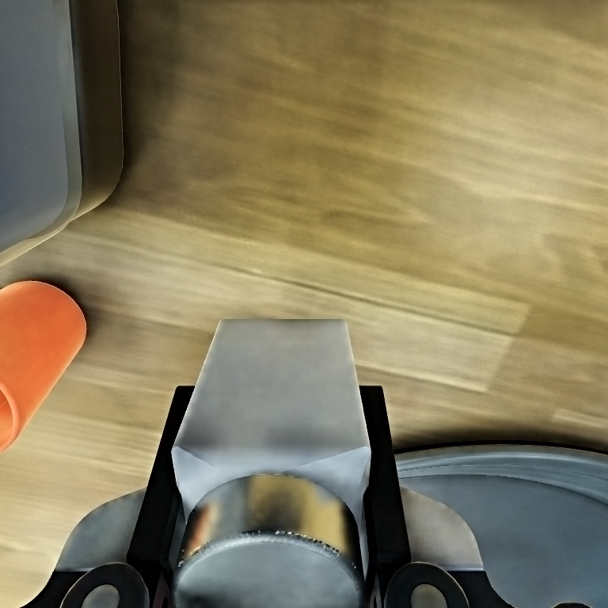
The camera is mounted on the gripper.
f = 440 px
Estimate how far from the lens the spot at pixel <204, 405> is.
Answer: 85mm
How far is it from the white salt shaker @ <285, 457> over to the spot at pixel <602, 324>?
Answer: 149mm
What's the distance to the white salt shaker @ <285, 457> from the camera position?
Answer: 74mm
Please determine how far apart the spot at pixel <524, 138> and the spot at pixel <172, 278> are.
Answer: 124mm
